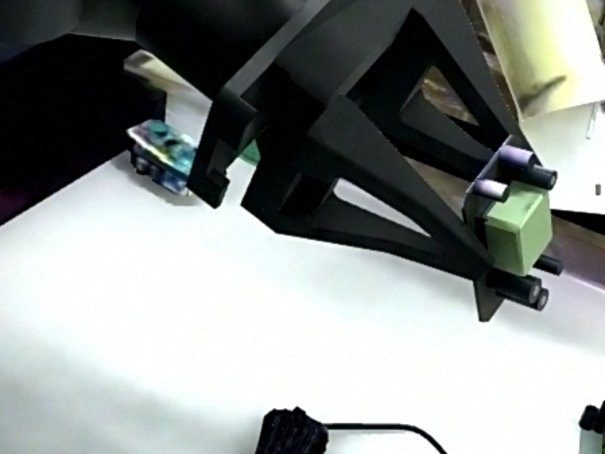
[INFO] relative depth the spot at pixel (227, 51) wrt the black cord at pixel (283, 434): -12.4 cm
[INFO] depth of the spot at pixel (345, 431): 51.4 cm
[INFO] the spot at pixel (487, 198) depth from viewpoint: 37.0 cm
